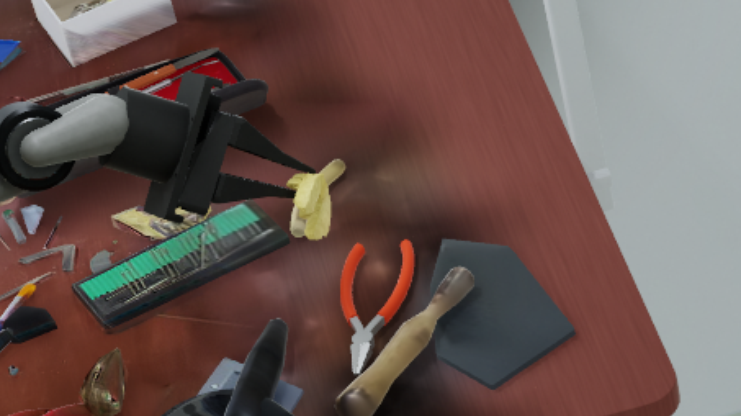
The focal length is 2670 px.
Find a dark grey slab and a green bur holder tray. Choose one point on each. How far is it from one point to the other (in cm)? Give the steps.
Dark grey slab: pixel (470, 336), depth ≈ 182.3 cm
Green bur holder tray: pixel (161, 264), depth ≈ 198.0 cm
Difference across the image ≈ 21.6 cm
Depth difference = 198.0 − 182.3 = 15.7 cm
Total distance = √(difference across the image² + depth difference²) = √(21.6² + 15.7²) = 26.7 cm
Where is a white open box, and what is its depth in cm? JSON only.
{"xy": [136, 7], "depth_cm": 223.8}
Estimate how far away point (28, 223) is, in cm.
207.2
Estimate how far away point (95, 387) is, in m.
1.86
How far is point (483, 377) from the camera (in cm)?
178.9
